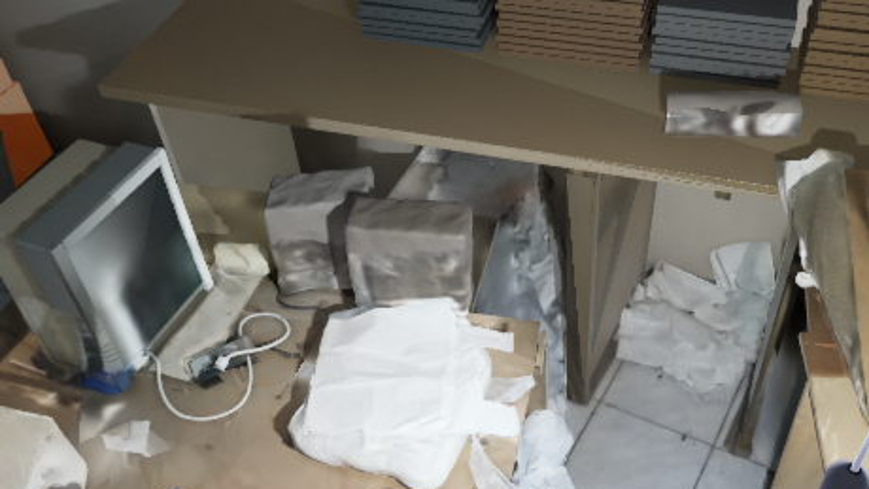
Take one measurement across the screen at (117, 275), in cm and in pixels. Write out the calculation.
Real size ≈ 47.9 cm
Edge pixels: (51, 160), (158, 345)
Size in pixels = sqrt((158 - 51)^2 + (345 - 160)^2) = 214 px
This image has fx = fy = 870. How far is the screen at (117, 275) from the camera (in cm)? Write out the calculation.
Distance from the camera = focal length * real size / size in pixels = 870 * 47.9 / 214 = 194.7 cm
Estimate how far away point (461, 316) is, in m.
2.04
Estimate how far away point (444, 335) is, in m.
1.96
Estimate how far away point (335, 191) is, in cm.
200.0
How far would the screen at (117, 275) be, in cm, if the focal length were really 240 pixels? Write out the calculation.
Distance from the camera = focal length * real size / size in pixels = 240 * 47.9 / 214 = 53.7 cm
